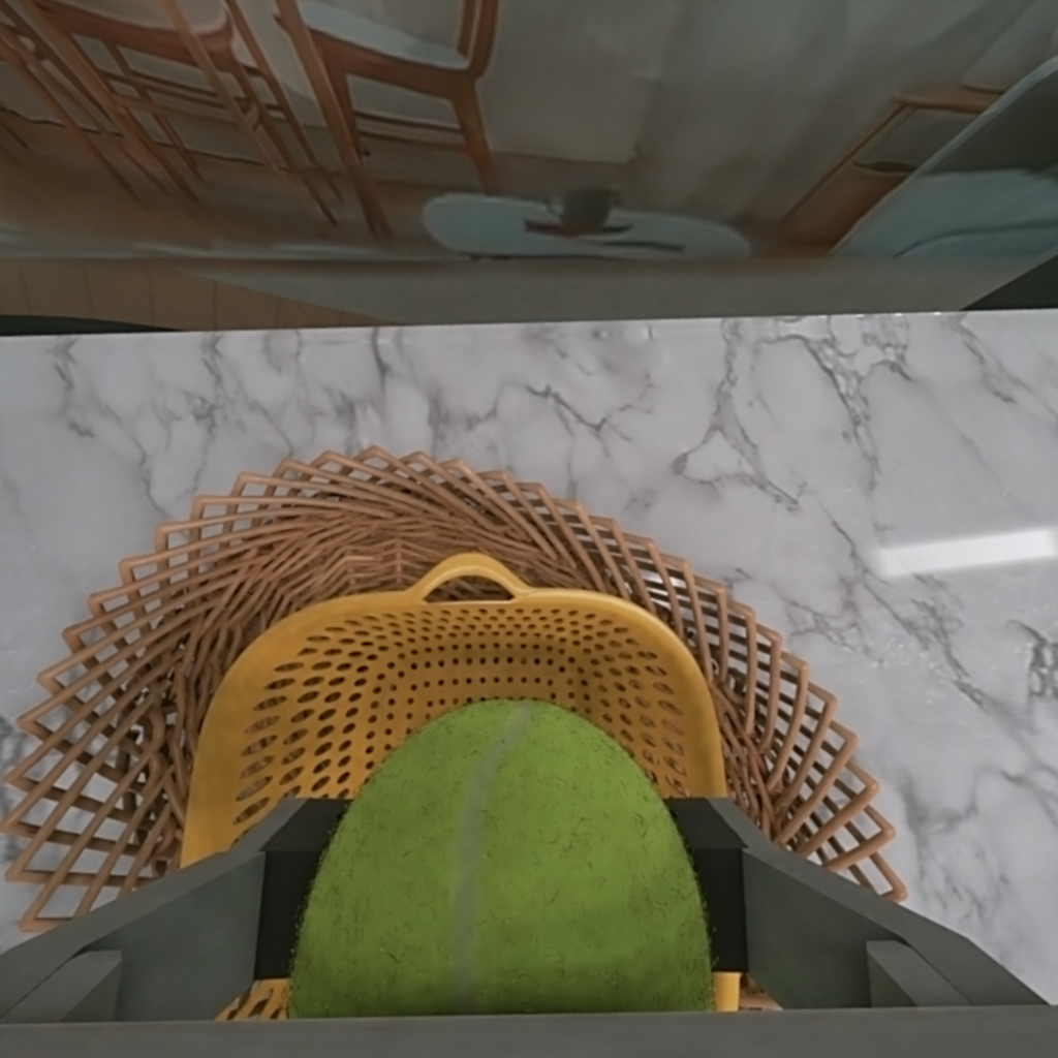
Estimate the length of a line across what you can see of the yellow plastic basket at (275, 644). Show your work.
Physical size ≈ 15.3 cm
Edges: (202, 726), (695, 661)
Size in the image = √((695 - 202)² + (726 - 661)²) = 497 px
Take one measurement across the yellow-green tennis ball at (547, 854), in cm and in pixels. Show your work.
Physical size ≈ 5.3 cm
Edges: (319, 859), (687, 852)
Size in the image = √((687 - 319)² + (859 - 852)²) = 368 px
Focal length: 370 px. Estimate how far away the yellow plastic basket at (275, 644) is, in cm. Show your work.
Distance = focal length · physical size / size in the image = 370 · 15.3 / 497 = 11.4 cm
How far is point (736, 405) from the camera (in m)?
0.227
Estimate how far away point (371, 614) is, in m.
0.124
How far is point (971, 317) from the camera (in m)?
0.247
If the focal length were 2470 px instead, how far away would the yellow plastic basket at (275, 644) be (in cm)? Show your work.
Distance = focal length · physical size / size in the image = 2470 · 15.3 / 497 = 76.0 cm
